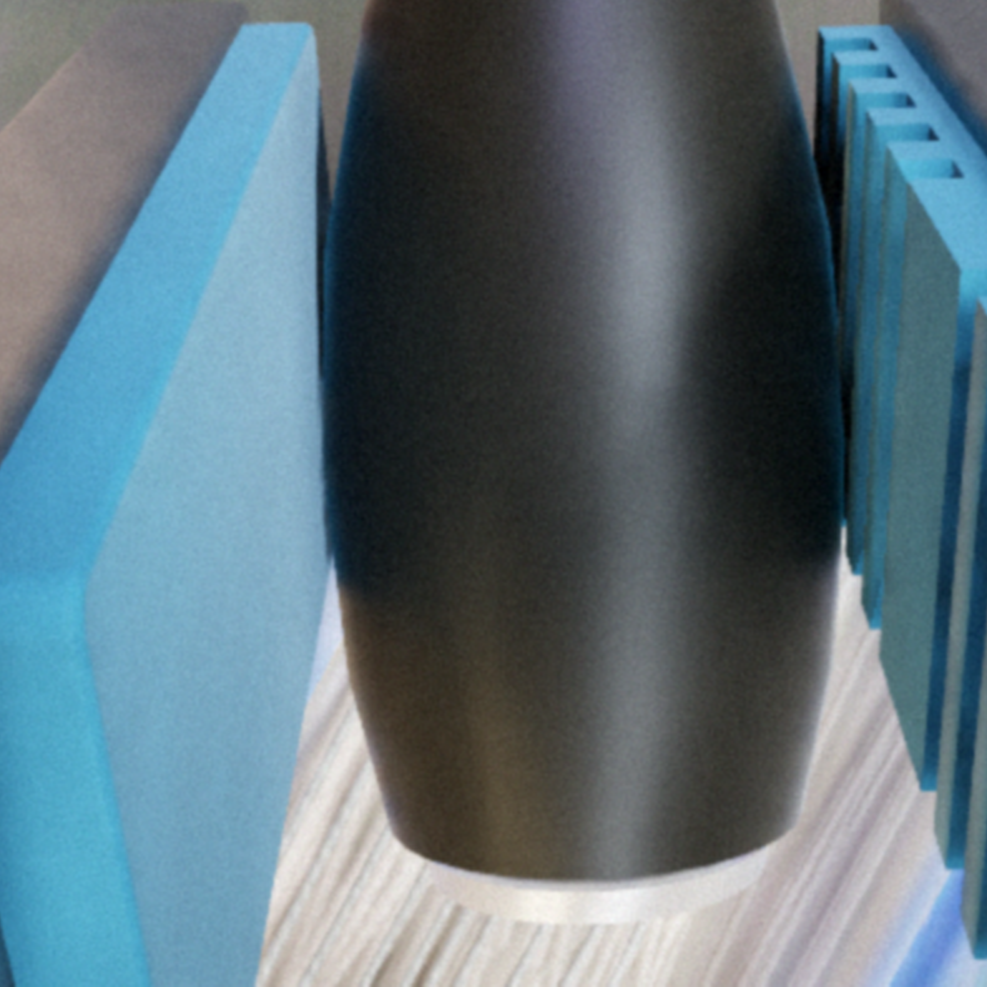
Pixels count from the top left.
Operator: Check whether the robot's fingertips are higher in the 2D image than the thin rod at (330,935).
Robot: yes
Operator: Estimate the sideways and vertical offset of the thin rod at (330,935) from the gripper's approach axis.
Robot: left 0.022 meters; down 0.082 meters
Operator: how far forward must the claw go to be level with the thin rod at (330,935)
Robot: 0.040 meters
